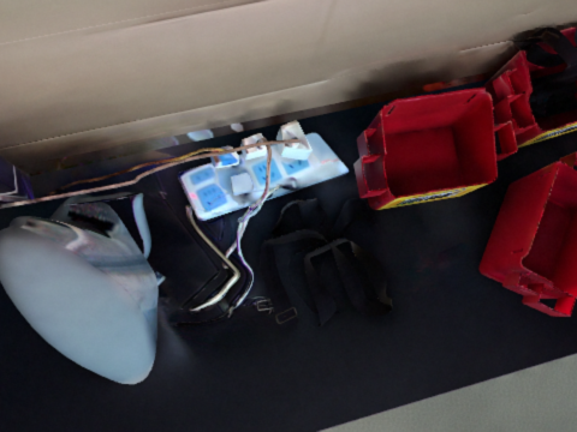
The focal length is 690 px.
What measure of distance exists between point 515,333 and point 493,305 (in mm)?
51

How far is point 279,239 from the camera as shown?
0.948 m

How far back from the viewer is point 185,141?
97.8cm

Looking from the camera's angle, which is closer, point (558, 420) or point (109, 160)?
point (109, 160)

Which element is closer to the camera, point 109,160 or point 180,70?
point 180,70

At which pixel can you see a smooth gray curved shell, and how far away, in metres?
(82, 280), 0.796 metres

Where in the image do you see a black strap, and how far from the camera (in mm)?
(277, 299), 946 mm

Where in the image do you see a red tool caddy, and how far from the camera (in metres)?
(564, 255), 0.993 metres

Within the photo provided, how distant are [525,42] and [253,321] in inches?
20.38

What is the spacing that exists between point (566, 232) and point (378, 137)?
0.349 meters

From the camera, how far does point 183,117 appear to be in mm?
889

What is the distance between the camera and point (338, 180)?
99.3 centimetres

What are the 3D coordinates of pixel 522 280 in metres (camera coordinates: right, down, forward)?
(0.316, 0.087, 0.921)

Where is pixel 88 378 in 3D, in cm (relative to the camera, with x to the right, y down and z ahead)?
(-26.8, 21.8, 92.0)

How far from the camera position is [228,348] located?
0.945 m

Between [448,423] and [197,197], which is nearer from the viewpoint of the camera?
[197,197]

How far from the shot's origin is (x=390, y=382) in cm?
96.4

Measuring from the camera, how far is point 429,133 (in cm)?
101.6

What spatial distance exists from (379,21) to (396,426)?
1.230 m

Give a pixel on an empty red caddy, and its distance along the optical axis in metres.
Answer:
(392,165), 1.003 metres

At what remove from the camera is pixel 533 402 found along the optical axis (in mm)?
1738
